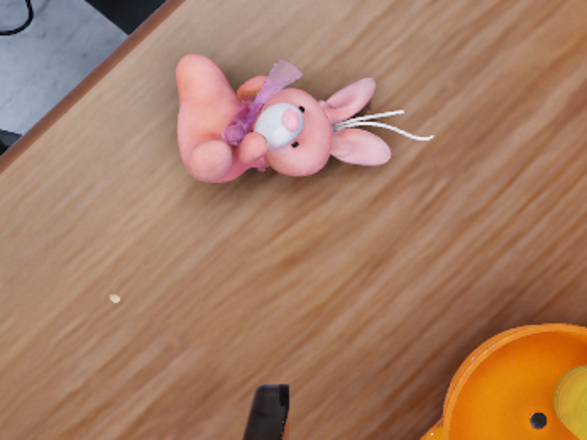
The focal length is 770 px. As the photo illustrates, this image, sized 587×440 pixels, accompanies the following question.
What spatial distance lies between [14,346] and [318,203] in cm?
14.2

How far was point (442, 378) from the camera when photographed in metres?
0.326

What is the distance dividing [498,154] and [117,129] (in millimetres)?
162

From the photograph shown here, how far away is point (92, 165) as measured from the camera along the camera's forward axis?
0.329m

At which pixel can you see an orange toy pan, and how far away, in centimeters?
[498, 400], 32.1 centimeters

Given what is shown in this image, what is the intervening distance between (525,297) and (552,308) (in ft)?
0.042

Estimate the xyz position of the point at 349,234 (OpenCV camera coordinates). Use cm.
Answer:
(2.4, 0.6, 32.6)

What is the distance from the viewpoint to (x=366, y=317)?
327 mm

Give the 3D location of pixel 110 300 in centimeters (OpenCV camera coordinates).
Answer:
(-7.7, 3.4, 33.0)

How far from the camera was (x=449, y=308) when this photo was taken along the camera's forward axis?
0.326 m

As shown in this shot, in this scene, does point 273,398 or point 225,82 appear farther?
point 225,82

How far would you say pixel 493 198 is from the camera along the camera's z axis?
0.324 meters

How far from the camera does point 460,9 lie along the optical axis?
1.056ft

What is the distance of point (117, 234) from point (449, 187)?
142mm

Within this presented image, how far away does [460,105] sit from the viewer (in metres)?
0.323

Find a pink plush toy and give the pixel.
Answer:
(254, 131)

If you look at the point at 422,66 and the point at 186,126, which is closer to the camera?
the point at 186,126

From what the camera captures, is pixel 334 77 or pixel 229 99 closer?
pixel 229 99

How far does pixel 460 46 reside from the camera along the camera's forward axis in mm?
322
